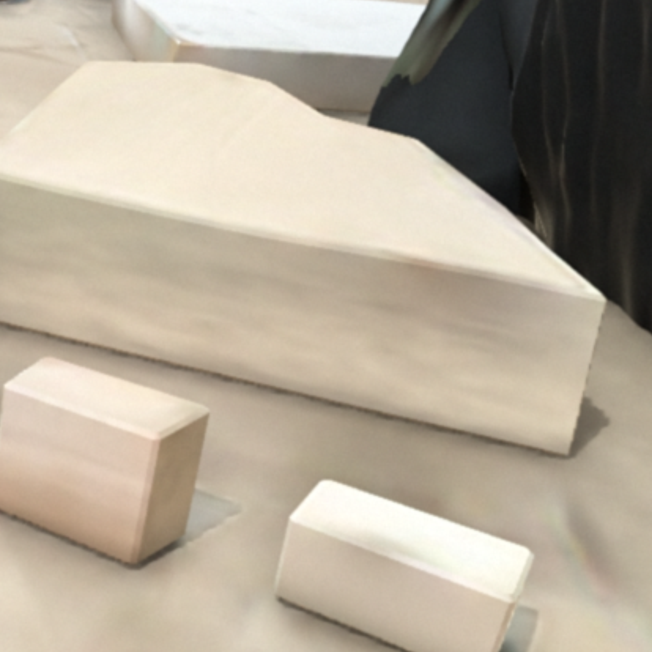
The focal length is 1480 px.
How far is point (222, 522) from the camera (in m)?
0.230
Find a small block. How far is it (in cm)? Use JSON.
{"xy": [136, 474], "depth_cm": 20.8}
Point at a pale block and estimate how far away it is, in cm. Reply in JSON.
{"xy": [375, 225], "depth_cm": 27.6}
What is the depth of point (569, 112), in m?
0.347
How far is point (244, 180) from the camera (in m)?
0.287
